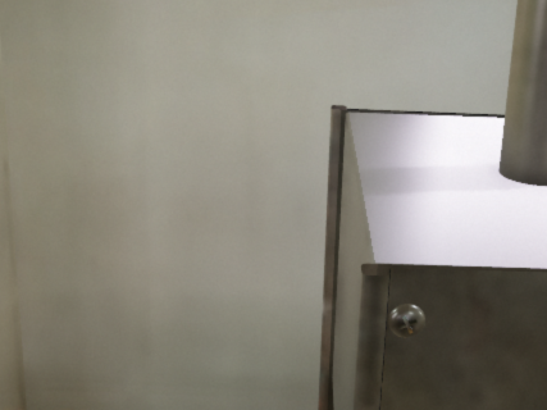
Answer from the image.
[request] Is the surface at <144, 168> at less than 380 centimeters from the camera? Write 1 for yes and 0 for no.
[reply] 1
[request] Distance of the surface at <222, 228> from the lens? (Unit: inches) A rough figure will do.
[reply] 85 inches
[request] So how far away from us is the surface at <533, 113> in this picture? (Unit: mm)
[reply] 254 millimeters
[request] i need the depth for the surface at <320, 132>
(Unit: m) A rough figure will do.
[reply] 2.05 meters
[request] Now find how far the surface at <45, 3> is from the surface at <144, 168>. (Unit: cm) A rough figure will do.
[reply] 44 centimeters
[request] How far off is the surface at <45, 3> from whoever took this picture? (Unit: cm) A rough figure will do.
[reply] 198 centimeters
